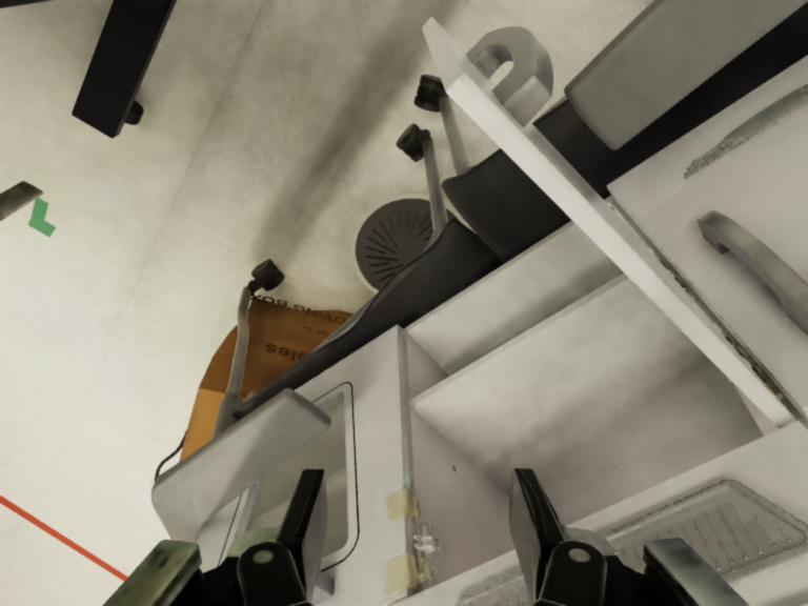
In the gripper frame, the vertical correction needed to align with the cabinet door at column 513, row 105 is 12.2 cm up.
Depth-wise, along the approach, pixel column 728, row 552 lies in front of the fingers by 5.7 cm.
In the pointing direction, the distance still to close between the jaws and the cabinet door at column 513, row 105 is 7.6 cm.
Aligning the claw with pixel column 781, row 155 in the gripper frame takes 26.6 cm right and 10.6 cm up.
